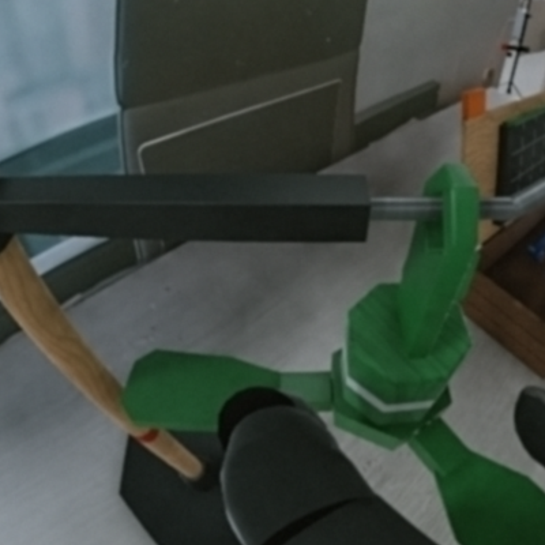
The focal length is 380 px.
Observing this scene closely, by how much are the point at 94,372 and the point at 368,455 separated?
0.258 meters

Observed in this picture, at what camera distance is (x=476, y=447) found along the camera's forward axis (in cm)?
29.8

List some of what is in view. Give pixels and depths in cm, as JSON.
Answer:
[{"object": "fan motor", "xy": [413, 342], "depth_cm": 9.3}]

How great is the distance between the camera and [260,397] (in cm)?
9.2

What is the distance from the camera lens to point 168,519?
27.1cm

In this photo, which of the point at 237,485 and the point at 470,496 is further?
the point at 470,496

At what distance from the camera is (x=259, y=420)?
7.1cm

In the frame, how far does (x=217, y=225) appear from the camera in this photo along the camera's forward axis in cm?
7.3

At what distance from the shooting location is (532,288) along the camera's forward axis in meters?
0.401

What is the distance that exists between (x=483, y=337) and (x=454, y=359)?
1.096 feet

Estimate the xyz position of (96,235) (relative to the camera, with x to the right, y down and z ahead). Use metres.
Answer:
(-0.039, -0.007, 0.078)

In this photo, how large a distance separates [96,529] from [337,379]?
0.306m

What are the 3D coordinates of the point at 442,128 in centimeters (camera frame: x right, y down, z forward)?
(34.4, -29.0, 68.6)

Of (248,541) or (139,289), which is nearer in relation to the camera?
(248,541)

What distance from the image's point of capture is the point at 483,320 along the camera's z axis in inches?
14.67

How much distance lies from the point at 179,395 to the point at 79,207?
0.092 m

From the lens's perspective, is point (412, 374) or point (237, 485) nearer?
point (237, 485)

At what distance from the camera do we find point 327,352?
0.387 metres
